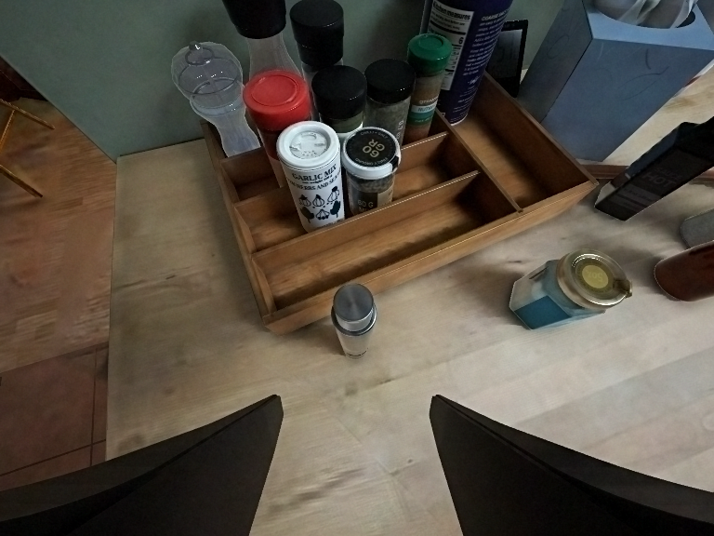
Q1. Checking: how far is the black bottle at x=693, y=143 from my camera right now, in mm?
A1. About 243 mm

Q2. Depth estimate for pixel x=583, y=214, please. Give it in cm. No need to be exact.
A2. About 33 cm

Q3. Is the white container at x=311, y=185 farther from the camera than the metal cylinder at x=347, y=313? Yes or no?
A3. Yes

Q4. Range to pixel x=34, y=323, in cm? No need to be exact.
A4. About 121 cm

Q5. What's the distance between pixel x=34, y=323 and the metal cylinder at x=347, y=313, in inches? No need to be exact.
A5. About 70 in

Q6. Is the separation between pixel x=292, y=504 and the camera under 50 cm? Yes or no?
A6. Yes

